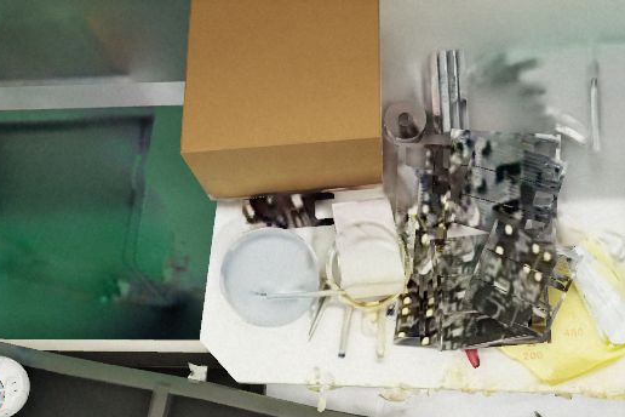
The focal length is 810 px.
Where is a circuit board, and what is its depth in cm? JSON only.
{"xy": [463, 249], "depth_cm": 81.3}
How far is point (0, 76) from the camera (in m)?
1.050
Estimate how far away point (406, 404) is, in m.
0.904
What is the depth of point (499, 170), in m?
0.826
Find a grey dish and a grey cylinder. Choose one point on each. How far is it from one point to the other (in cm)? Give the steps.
Grey dish: at (290, 255), depth ≈ 86.1 cm
Grey cylinder: at (403, 113), depth ≈ 86.1 cm
Difference across the image ≈ 19.3 cm
Depth difference = 86.1 - 86.1 = 0.0 cm
Straight-line distance = √(difference across the image² + depth difference²) = √(19.3² + 0.0²) = 19.3 cm
